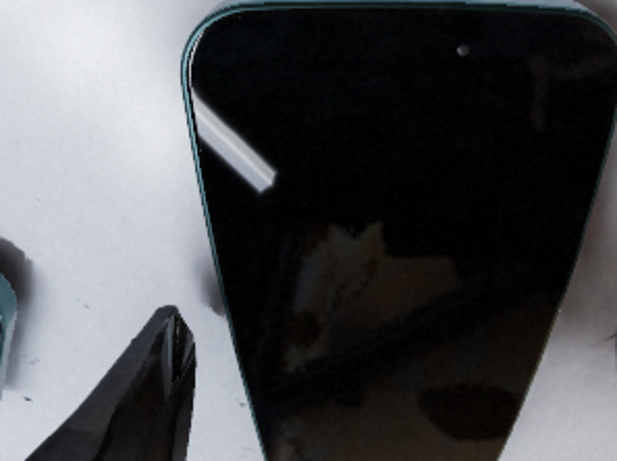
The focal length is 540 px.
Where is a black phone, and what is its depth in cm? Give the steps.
Pixel: (383, 264)
Edge pixels: (207, 237), (583, 237)
Span in pixels = 583 - 207 = 376 px
Real span ≈ 7.0 cm
Depth = focal length · real span / span in pixels = 540 · 7.0 / 376 = 10.1 cm
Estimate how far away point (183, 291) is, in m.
0.117
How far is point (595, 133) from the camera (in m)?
0.084
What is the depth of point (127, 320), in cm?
12.2
